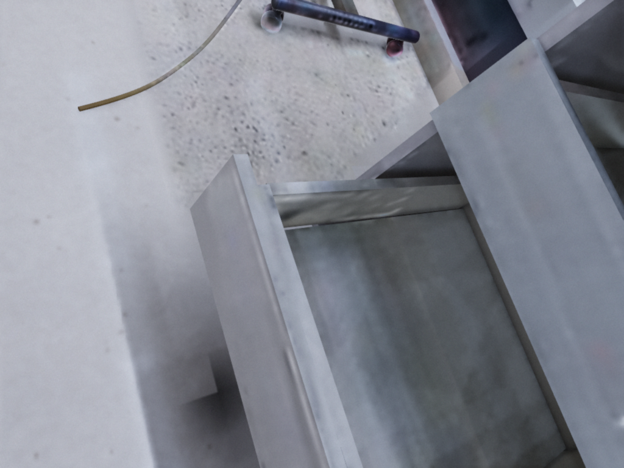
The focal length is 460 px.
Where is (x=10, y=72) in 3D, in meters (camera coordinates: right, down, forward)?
(-0.470, -0.252, 0.722)

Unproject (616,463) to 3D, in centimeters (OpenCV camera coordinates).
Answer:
(30.9, 23.3, 47.1)

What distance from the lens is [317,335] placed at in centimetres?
49.4

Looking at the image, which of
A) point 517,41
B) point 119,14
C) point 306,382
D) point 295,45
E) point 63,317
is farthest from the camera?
point 517,41

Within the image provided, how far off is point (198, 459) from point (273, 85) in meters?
0.76

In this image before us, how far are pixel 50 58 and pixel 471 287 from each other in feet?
2.74

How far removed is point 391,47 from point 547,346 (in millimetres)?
1036

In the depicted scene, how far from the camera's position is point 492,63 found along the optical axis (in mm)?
1297

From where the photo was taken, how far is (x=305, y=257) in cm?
68.1

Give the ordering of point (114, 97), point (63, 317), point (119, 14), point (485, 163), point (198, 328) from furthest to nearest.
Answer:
point (119, 14) > point (114, 97) > point (198, 328) > point (63, 317) > point (485, 163)

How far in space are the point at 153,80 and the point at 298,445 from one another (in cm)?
69.4

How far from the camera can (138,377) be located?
0.65 meters

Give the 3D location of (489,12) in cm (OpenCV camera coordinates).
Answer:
(49.4, -61.5, 128.9)

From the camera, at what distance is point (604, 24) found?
49.0 cm

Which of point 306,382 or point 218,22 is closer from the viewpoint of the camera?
point 306,382

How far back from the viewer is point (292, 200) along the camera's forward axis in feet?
1.93

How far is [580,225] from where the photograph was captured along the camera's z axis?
18.64 inches

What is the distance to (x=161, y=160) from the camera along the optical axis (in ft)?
2.65

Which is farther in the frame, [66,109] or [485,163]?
[66,109]

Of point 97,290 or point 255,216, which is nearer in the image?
point 255,216

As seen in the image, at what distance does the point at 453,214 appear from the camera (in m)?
0.92

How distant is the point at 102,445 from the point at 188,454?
0.12m

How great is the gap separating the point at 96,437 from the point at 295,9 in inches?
35.92
